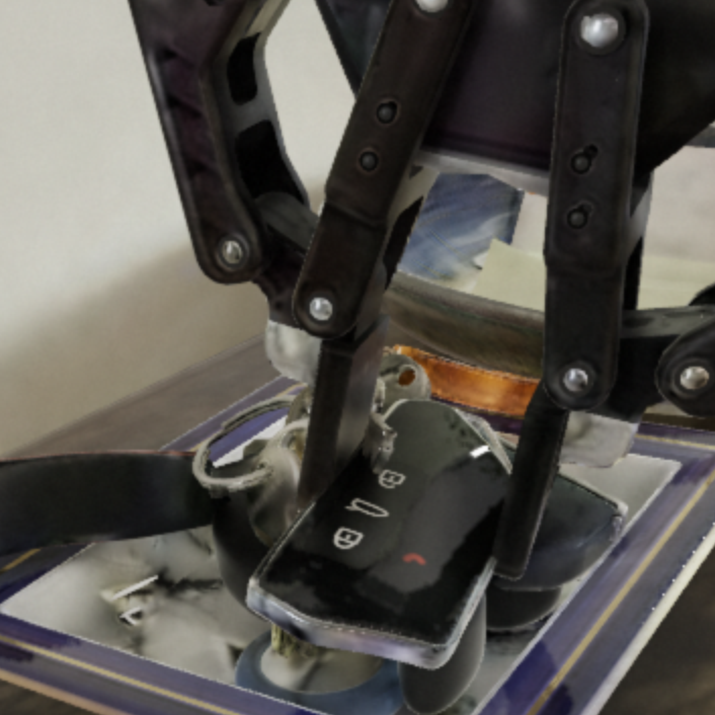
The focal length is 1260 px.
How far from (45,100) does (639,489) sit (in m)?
0.229

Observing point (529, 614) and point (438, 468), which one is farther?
point (529, 614)

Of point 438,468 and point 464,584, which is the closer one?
point 464,584

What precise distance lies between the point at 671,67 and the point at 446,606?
9.5 cm

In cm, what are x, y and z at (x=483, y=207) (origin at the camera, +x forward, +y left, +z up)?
(55.6, -5.2, 6.2)

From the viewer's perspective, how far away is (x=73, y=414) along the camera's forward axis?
0.444 metres

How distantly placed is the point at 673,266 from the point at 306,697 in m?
0.304

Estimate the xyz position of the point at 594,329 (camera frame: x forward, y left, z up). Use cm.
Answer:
(21.4, -3.9, 0.4)

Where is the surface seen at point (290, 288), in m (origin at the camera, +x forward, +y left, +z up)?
(0.236, 0.012, 0.012)

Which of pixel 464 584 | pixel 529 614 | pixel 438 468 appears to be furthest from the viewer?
pixel 529 614

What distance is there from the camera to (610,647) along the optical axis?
233 millimetres

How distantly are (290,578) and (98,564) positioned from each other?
79 millimetres

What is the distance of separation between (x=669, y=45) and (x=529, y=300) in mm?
250

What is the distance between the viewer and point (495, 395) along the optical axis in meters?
0.323

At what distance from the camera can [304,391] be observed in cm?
28.4

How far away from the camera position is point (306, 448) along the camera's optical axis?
0.244m

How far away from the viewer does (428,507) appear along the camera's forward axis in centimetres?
24.3

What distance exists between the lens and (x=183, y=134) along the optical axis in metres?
0.225

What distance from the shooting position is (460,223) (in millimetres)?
544

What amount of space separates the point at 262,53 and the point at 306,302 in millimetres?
48

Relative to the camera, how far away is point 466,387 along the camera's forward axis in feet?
1.038

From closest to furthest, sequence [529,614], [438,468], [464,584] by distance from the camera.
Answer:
[464,584] → [438,468] → [529,614]
